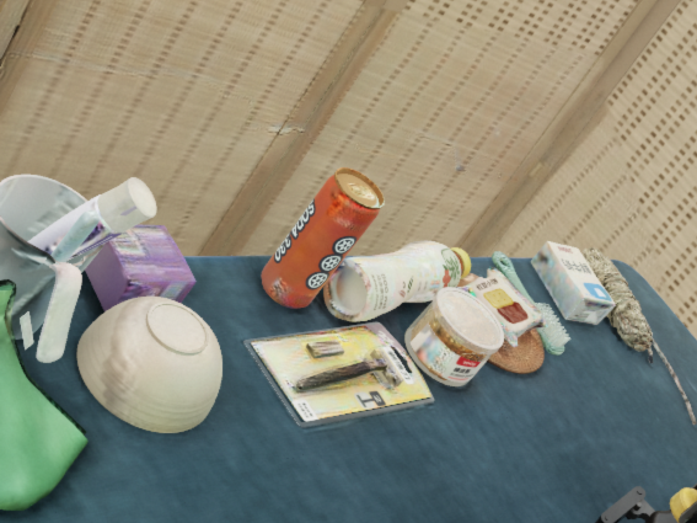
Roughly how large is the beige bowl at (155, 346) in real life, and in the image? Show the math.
Physical size ~ 11.6 cm
Edges: (103, 313), (206, 416)
Apparent size = sqrt((206 - 103)**2 + (416 - 313)**2) = 146 px
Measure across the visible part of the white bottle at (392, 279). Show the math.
Physical size ~ 5.7 cm
Edges: (384, 253), (400, 304)
Apparent size = sqrt((400 - 384)**2 + (304 - 253)**2) = 53 px
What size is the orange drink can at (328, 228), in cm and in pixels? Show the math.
Physical size ~ 15.0 cm
Edges: (275, 300), (367, 177)
Apparent size = sqrt((367 - 275)**2 + (300 - 177)**2) = 154 px
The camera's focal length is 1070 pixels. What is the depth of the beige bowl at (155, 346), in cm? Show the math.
Distance from the camera = focal length * physical size / apparent size = 1070 * 11.6 / 146 = 85.0 cm
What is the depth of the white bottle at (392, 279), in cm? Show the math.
Distance from the camera = focal length * physical size / apparent size = 1070 * 5.7 / 53 = 115.1 cm
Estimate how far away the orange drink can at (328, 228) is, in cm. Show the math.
Distance from the camera = focal length * physical size / apparent size = 1070 * 15.0 / 154 = 104.2 cm
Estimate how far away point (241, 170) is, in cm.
181.2
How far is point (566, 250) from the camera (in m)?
1.443
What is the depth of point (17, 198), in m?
0.813
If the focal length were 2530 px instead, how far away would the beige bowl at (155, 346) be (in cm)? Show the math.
Distance from the camera = focal length * physical size / apparent size = 2530 * 11.6 / 146 = 201.0 cm
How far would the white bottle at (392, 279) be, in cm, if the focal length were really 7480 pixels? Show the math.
Distance from the camera = focal length * physical size / apparent size = 7480 * 5.7 / 53 = 804.5 cm
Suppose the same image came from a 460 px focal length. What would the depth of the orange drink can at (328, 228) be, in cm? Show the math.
Distance from the camera = focal length * physical size / apparent size = 460 * 15.0 / 154 = 44.8 cm
